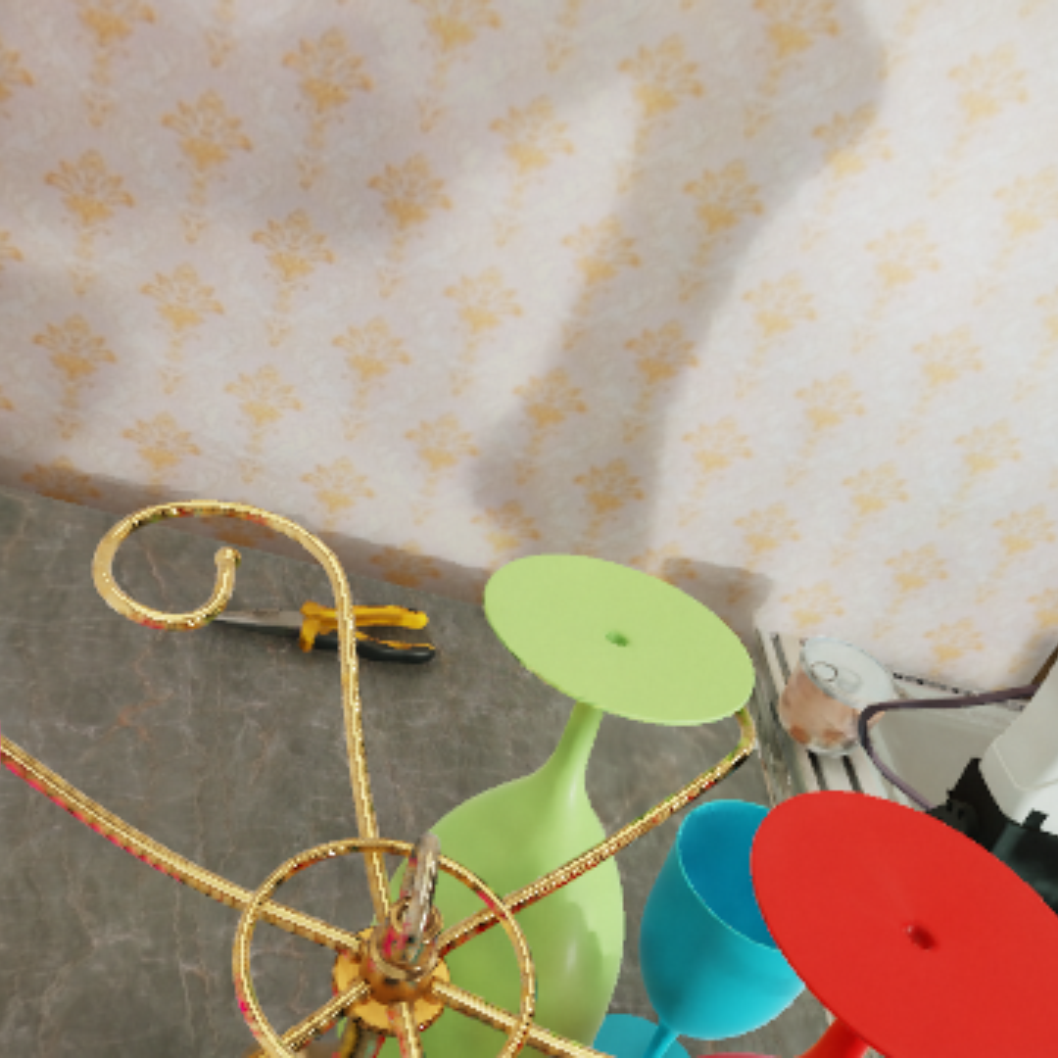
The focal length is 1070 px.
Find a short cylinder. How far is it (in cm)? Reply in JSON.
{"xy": [821, 686], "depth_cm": 80.6}
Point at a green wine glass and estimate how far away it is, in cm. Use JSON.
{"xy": [642, 668], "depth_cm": 27.7}
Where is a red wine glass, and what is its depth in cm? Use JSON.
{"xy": [962, 944], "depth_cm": 21.9}
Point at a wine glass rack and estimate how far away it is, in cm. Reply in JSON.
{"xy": [377, 968], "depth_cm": 19.3}
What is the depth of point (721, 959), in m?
0.446
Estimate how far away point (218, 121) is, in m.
0.732
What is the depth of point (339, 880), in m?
0.600
